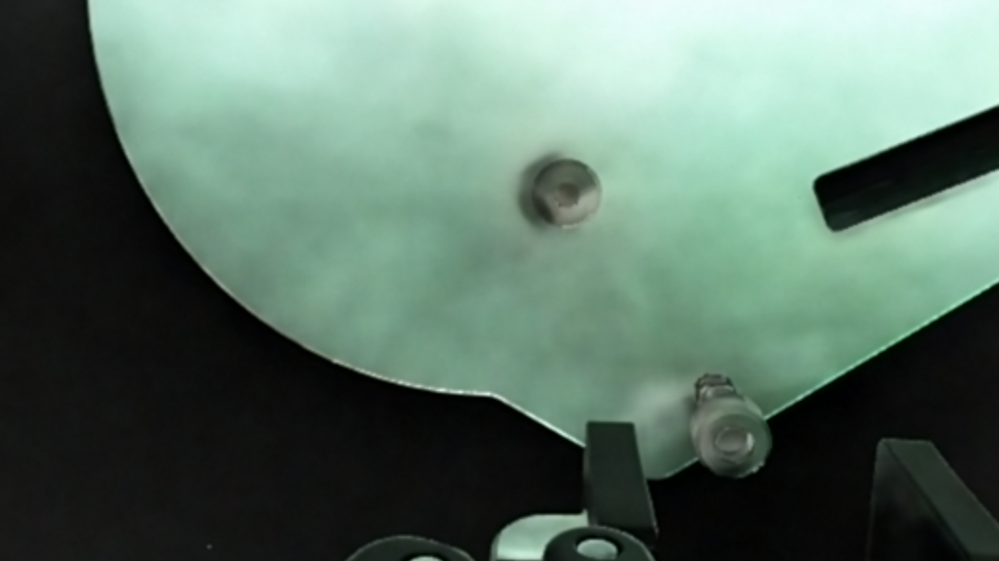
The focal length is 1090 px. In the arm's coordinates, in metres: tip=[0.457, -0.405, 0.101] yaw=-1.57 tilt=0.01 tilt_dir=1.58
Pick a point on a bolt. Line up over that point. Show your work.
Bolt: at (744, 432)
Where the gripper would land: (725, 431)
Error right in the picture ≈ 0.003 m
Error up in the picture ≈ 0.000 m
Picture right, in the arm's axes = (cos(yaw), sin(yaw)) = (cos(-1.57), sin(-1.57)) = (0.001, -1.000)
Picture up, in the arm's axes = (-sin(yaw), cos(yaw)) = (1.000, 0.001)
Move = error right · picture right + error up · picture up = 0.003 · (0.001, -1.000) + 0.000 · (1.000, 0.001) = (0.000, -0.003) m
Target = tip + move = (0.457, -0.405) + (0.000, -0.003) = (0.457, -0.408) m
Length of the move = √(0.000² + (-0.003)²) = 0.003 m
Already lined up (within 0.02 m)? 0.003 < 0.02, so yes
